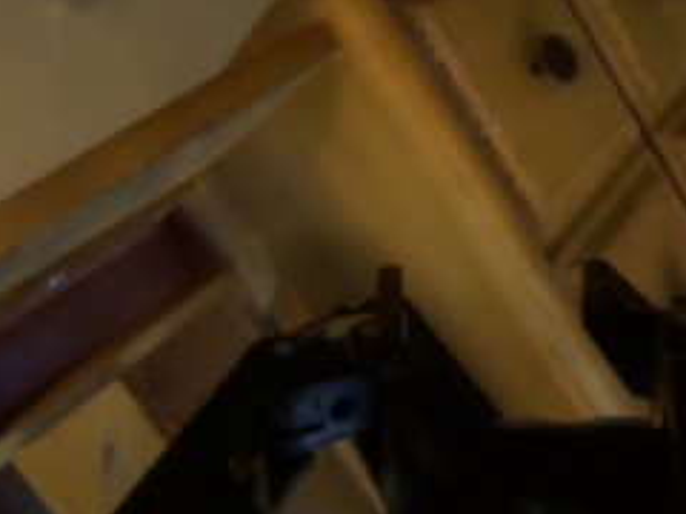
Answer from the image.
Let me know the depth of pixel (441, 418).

3.5 inches

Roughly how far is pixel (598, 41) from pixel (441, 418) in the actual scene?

14.3 inches

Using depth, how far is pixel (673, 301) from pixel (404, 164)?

8.4 inches

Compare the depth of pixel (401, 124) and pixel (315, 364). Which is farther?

pixel (401, 124)

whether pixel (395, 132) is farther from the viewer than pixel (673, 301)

no

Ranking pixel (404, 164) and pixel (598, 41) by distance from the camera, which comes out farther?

pixel (598, 41)

